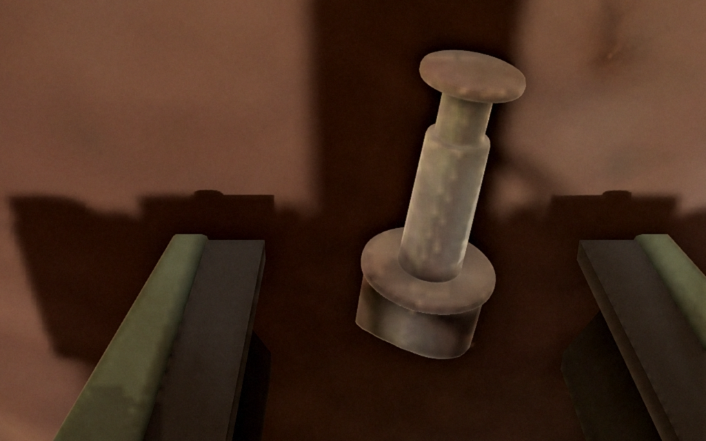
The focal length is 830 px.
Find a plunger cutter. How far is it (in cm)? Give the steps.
Location: (405, 280)
Opposite edges: (404, 349), (493, 57)
Span in pixels = √((493 − 404)² + (349 − 57)²) = 305 px
True span ≈ 4.3 cm
Depth = focal length × true span / span in pixels = 830 × 4.3 / 305 = 11.7 cm
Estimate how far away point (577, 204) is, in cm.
12.6
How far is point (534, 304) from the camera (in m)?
0.14
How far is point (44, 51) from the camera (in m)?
0.11
